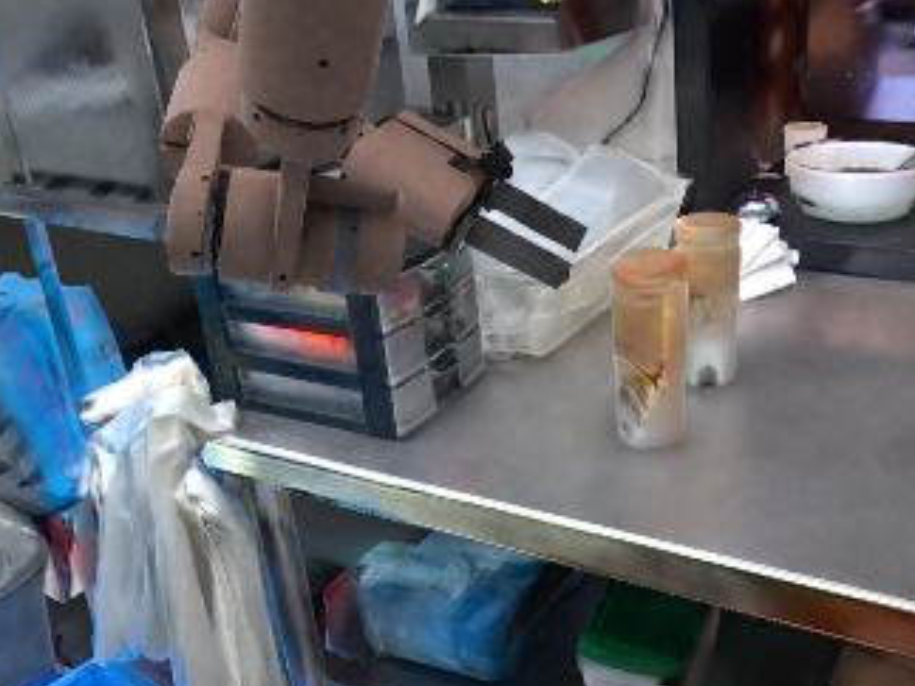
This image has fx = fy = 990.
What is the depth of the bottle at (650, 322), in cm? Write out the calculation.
True span ≈ 18.0 cm
Edge pixels: (650, 247), (650, 450)
Span in pixels = 450 - 247 = 203 px
Distance = focal length · true span / span in pixels = 990 · 18.0 / 203 = 87.8 cm
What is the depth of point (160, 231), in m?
1.01
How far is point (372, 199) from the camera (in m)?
0.61
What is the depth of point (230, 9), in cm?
78.1
